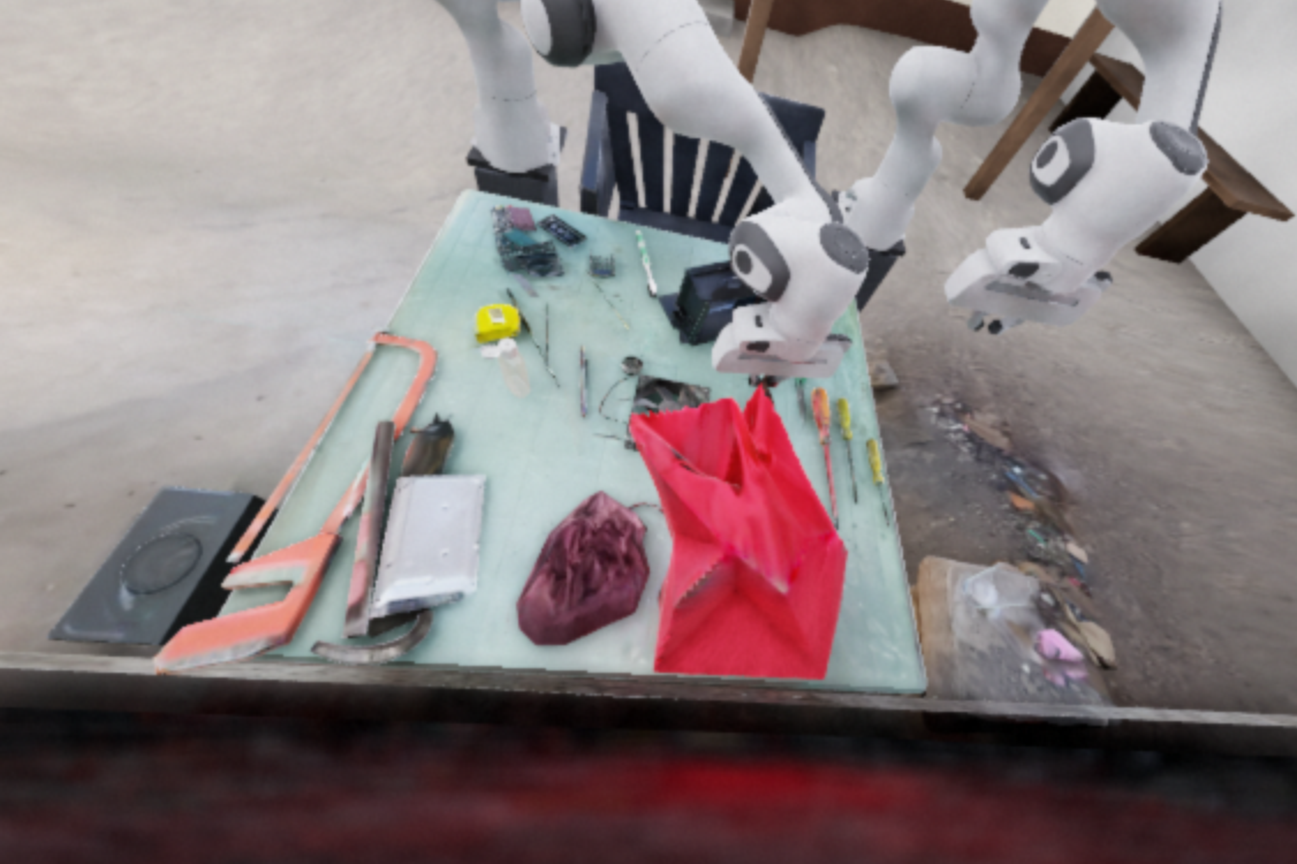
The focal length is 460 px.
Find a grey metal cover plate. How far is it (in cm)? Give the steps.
Location: (445, 505)
Endpoints: (422, 608), (432, 477)
Size in the image = √((432 - 422)² + (608 - 477)²) = 131 px
Real size ≈ 15.8 cm
Depth = focal length × real size / size in the image = 460 × 15.8 / 131 = 55.5 cm
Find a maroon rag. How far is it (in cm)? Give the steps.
Location: (604, 577)
Endpoints: (541, 551), (641, 594)
Size in the image = √((641 - 541)² + (594 - 551)²) = 109 px
Real size ≈ 14.0 cm
Depth = focal length × real size / size in the image = 460 × 14.0 / 109 = 59.1 cm
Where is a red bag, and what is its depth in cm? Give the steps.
Location: (775, 618)
Endpoints: (728, 398), (757, 677)
Size in the image = √((757 - 728)² + (677 - 398)²) = 281 px
Real size ≈ 27.9 cm
Depth = focal length × real size / size in the image = 460 × 27.9 / 281 = 45.7 cm
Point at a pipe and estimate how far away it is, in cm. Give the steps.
Location: (374, 489)
Endpoints: (353, 637), (388, 422)
Size in the image = √((388 - 353)² + (637 - 422)²) = 218 px
Real size ≈ 26.2 cm
Depth = focal length × real size / size in the image = 460 × 26.2 / 218 = 55.3 cm
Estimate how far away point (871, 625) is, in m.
0.644
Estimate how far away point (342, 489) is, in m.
0.595
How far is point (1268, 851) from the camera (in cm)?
27.8
